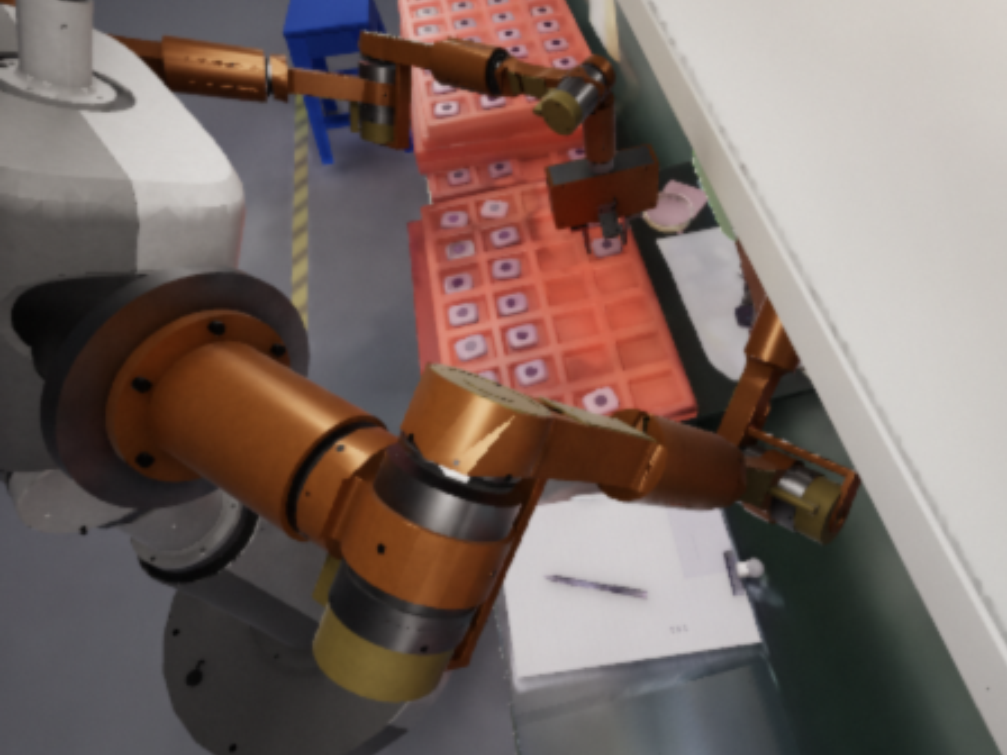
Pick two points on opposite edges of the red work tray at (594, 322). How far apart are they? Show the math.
Physical size ≈ 33.2 cm
Opposite edges: (438, 337), (653, 291)
Size in the image = √((653 - 438)² + (337 - 291)²) = 220 px
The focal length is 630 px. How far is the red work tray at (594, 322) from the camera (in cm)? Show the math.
Distance = focal length · physical size / size in the image = 630 · 33.2 / 220 = 95.1 cm
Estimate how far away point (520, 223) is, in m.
1.047
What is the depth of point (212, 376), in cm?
36.5
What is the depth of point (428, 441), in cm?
30.5
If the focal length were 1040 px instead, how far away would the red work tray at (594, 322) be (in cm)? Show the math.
Distance = focal length · physical size / size in the image = 1040 · 33.2 / 220 = 156.9 cm
